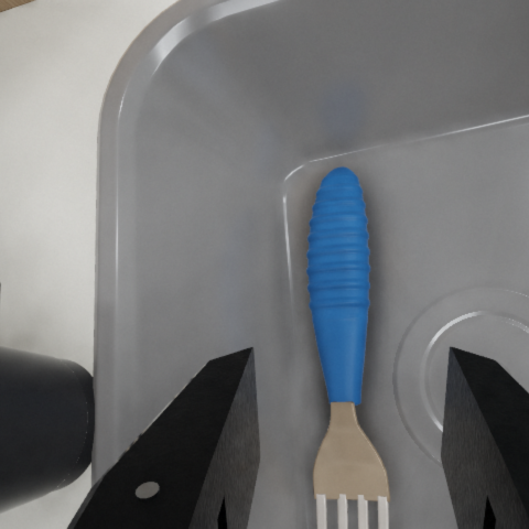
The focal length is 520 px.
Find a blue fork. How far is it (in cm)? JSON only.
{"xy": [344, 255], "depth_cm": 17.4}
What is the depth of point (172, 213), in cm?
16.3
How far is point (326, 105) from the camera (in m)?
0.184
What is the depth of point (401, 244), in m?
0.188
